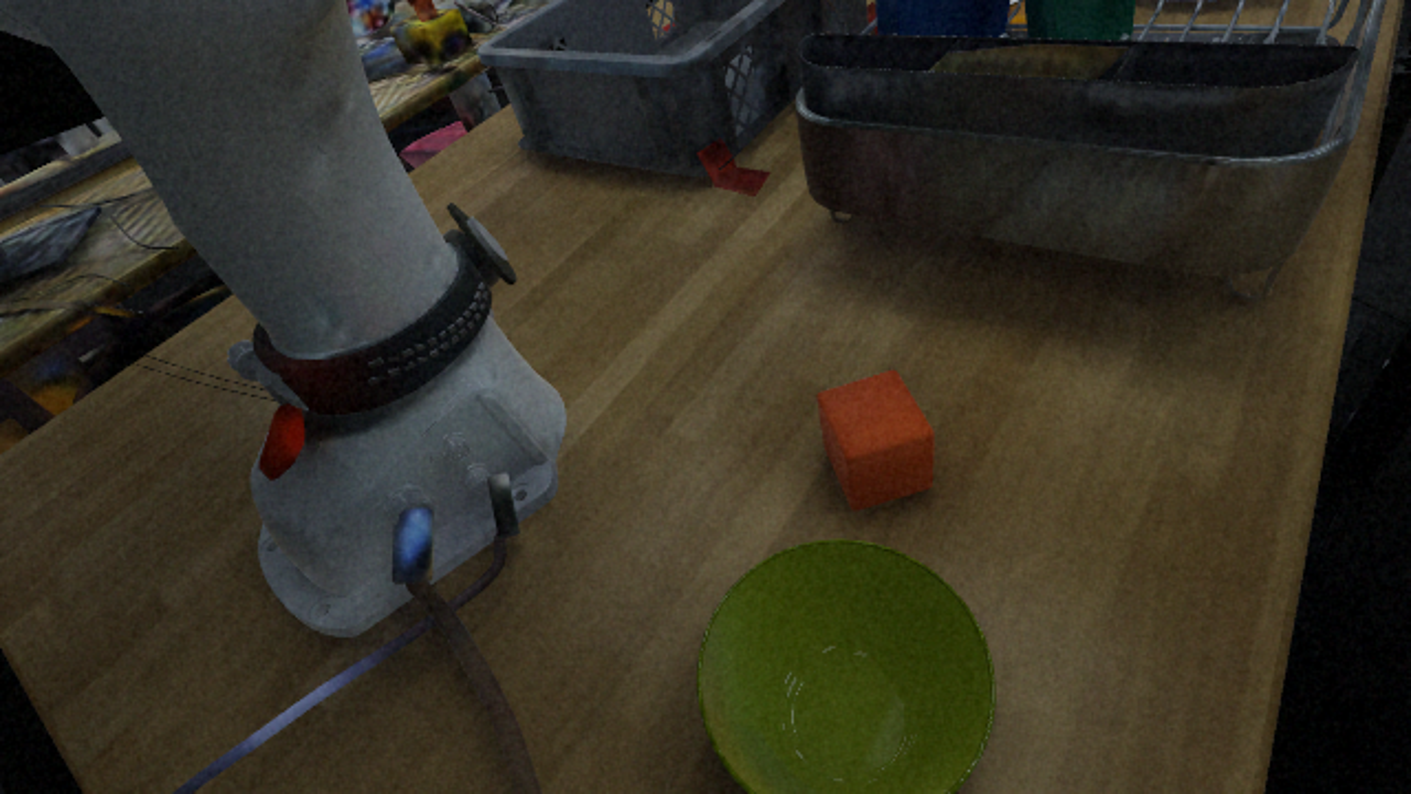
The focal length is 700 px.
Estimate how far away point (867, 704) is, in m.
0.33
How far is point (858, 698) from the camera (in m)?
0.33
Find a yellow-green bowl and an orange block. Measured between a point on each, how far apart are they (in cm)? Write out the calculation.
Yellow-green bowl: pixel (805, 678), depth ≈ 34.3 cm
Orange block: pixel (869, 411), depth ≈ 38.6 cm
Offset across the image ≈ 13.6 cm
Depth offset = 38.6 - 34.3 = 4.3 cm
Straight-line distance = √(offset across the image² + depth offset²) = √(13.6² + 4.3²) = 14.3 cm
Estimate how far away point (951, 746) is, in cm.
29.1
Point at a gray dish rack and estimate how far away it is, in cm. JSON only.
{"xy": [1173, 201], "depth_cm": 37.9}
